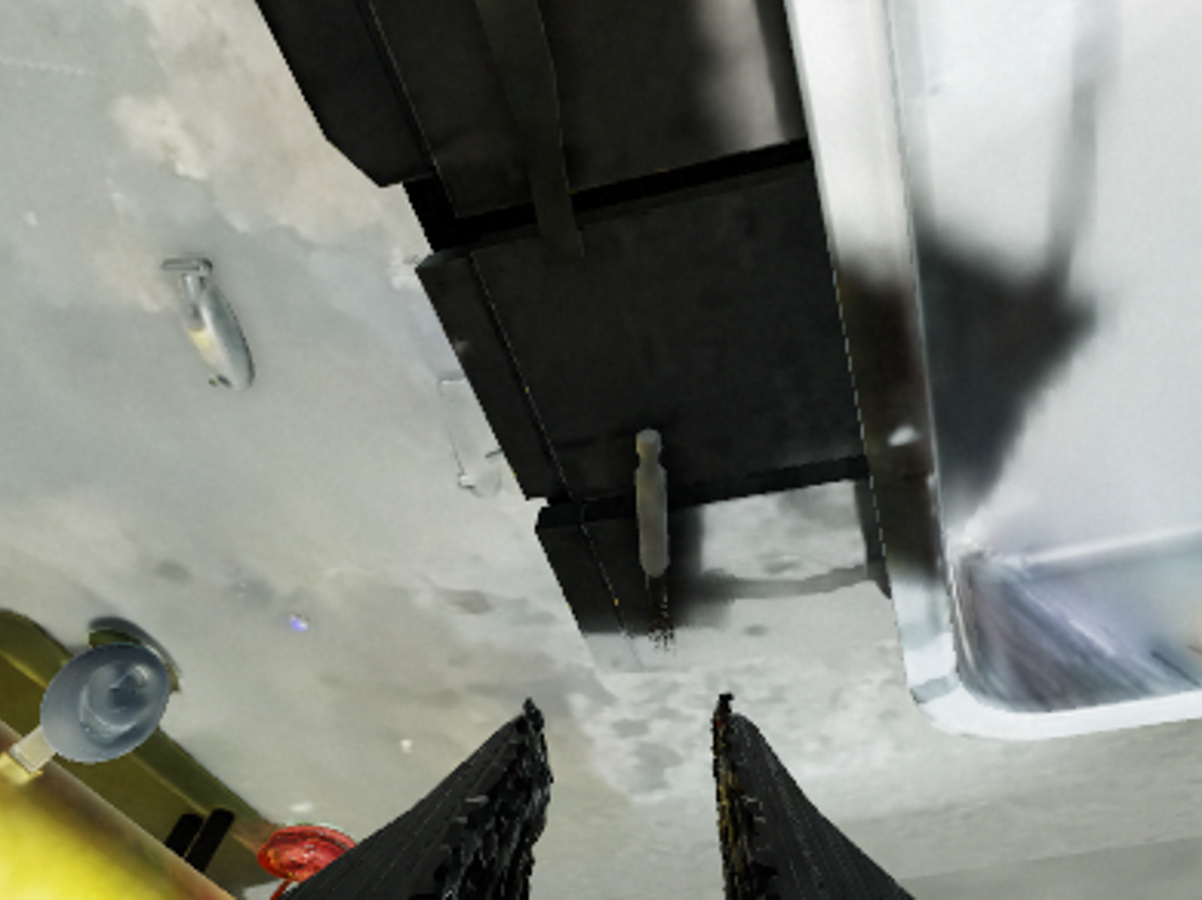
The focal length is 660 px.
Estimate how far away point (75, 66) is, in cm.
40.5
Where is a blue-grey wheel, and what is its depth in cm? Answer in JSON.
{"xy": [127, 695], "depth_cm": 67.3}
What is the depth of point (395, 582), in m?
0.66
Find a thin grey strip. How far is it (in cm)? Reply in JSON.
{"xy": [530, 109], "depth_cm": 13.0}
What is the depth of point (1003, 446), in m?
0.17
